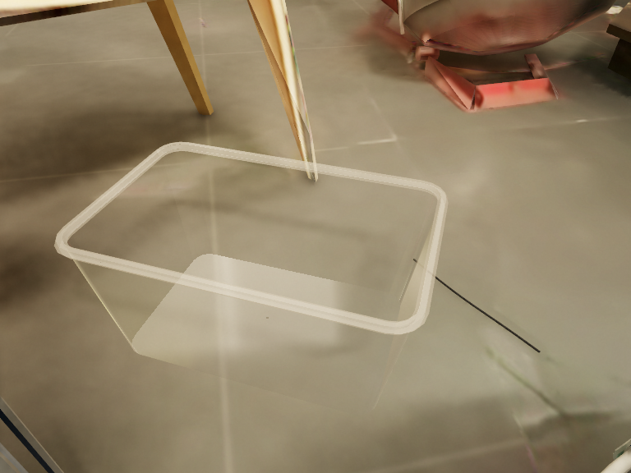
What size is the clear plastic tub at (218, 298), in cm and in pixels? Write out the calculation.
True size ≈ 33.9 cm
Opposite edges: (55, 239), (430, 304)
Size in the image = √((430 − 55)² + (304 − 239)²) = 381 px
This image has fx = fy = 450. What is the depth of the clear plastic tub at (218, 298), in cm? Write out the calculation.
Distance from the camera = focal length × true size ÷ size in the image = 450 × 33.9 ÷ 381 = 40.0 cm
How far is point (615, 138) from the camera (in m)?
0.929
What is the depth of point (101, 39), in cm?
139.7
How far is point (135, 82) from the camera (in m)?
1.133
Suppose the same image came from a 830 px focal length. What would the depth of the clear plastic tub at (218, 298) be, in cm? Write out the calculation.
Distance from the camera = focal length × true size ÷ size in the image = 830 × 33.9 ÷ 381 = 73.9 cm
